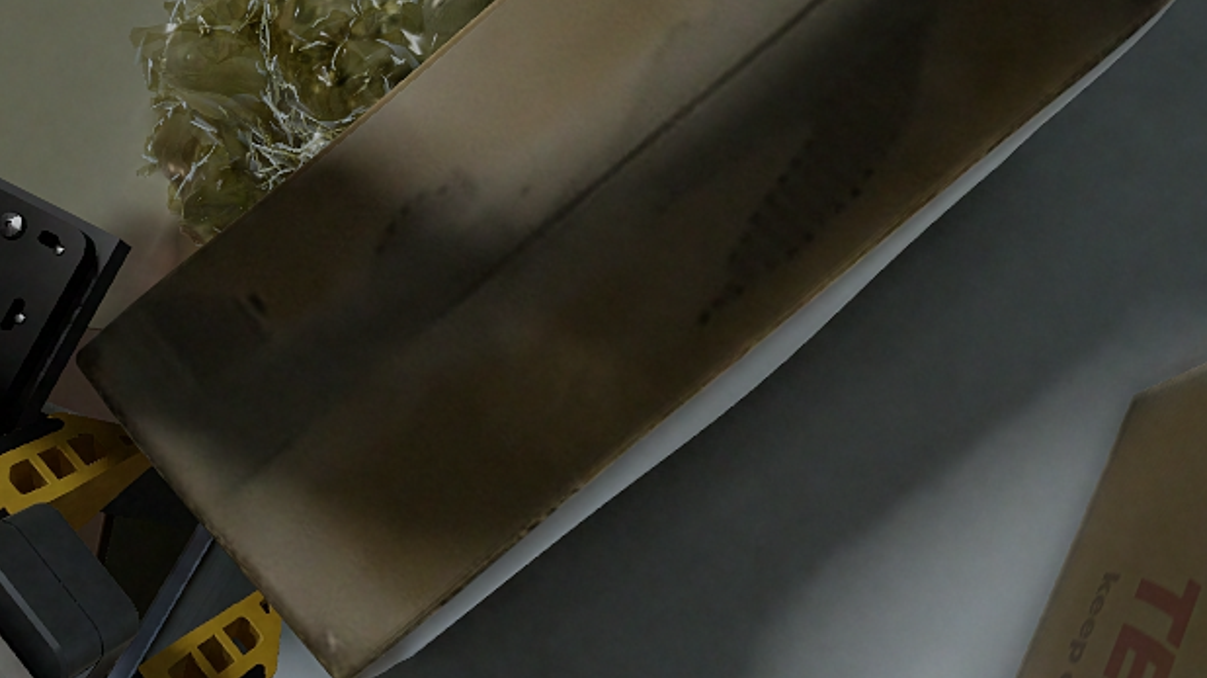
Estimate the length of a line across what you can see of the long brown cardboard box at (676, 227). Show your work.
Actual span ≈ 14.2 cm
Edge pixels: (490, 6), (786, 358)
Span in pixels = √((786 − 490)² + (358 − 6)²) = 460 px
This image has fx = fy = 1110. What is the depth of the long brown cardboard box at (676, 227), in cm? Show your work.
Distance from the camera = focal length × actual span ÷ span in pixels = 1110 × 14.2 ÷ 460 = 34.3 cm
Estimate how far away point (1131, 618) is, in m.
0.326
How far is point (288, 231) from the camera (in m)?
0.332
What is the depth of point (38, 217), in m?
0.469
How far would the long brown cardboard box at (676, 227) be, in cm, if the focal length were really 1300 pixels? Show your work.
Distance from the camera = focal length × actual span ÷ span in pixels = 1300 × 14.2 ÷ 460 = 40.1 cm
